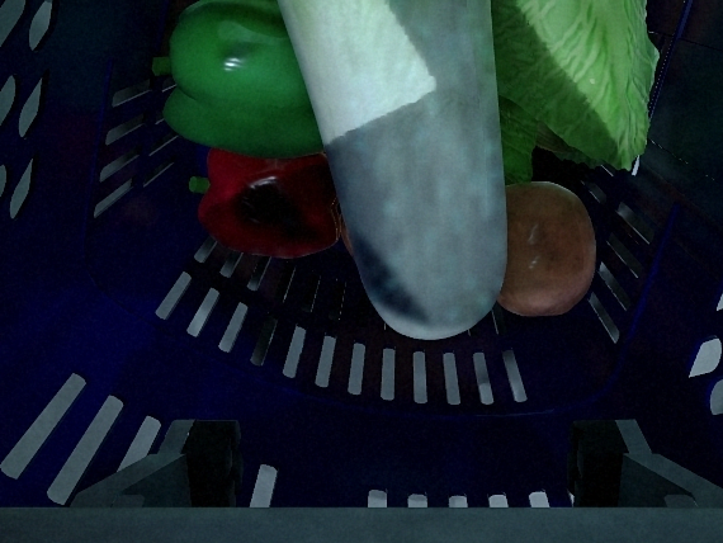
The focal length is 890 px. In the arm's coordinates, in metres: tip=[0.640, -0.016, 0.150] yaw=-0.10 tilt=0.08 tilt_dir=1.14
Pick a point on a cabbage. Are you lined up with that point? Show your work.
Cabbage: pixel (421, 99)
Where the gripper would land: (395, 268)
Gap right in the image ≈ 0.009 m
Gap up in the image ≈ 0.067 m
Image right, in the arm's axes = (cos(yaw), sin(yaw)) = (cos(-0.10), sin(-0.10)) = (0.995, -0.100)
Image up, in the arm's axes = (-sin(yaw), cos(yaw)) = (0.100, 0.995)
Move = gap right × image right + gap up × image up = 0.009 × (0.995, -0.100) + 0.067 × (0.100, 0.995) = (0.016, 0.066) m
Goal = tip + move = (0.640, -0.016) + (0.016, 0.066) = (0.656, 0.050) m
Distance to move = √(0.016² + 0.066²) = 0.068 m
Lined up (within 0.02 m)? 0.068 ≥ 0.02, so no
